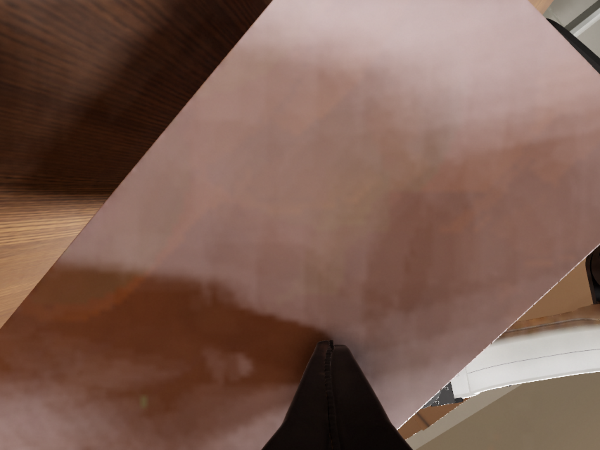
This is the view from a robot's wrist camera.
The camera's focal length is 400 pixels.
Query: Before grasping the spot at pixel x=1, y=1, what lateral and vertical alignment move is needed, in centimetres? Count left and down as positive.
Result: [9.0, -8.1]
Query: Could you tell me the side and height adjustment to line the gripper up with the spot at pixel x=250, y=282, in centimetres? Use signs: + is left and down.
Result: [2.0, -1.7]
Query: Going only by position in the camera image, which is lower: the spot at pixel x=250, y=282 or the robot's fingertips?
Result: the robot's fingertips
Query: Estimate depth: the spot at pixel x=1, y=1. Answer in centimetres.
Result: 10.9
